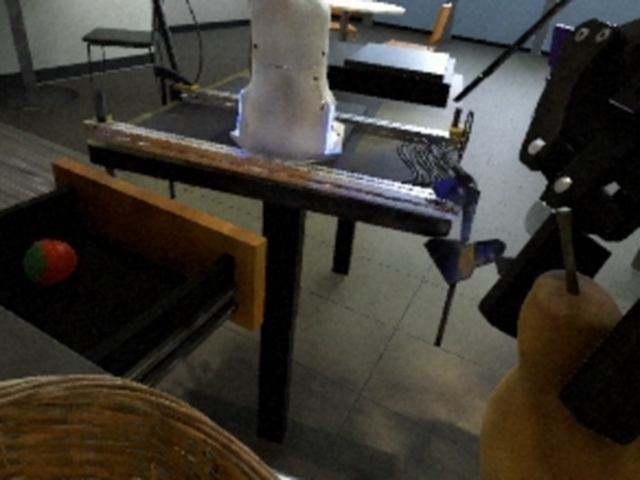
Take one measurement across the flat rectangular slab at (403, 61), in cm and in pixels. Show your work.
Physical size ≈ 23.7 cm
Edge pixels: (353, 54), (447, 68)
Size in the image = √((447 − 353)² + (68 − 54)²) = 95 px
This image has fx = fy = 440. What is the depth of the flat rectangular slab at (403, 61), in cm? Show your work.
Depth = focal length × physical size / size in the image = 440 × 23.7 / 95 = 109.8 cm
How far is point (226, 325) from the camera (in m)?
1.417
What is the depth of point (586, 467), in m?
0.109
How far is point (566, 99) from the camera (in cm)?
14.4
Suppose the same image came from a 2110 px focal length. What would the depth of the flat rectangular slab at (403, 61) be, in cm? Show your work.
Depth = focal length × physical size / size in the image = 2110 × 23.7 / 95 = 526.4 cm
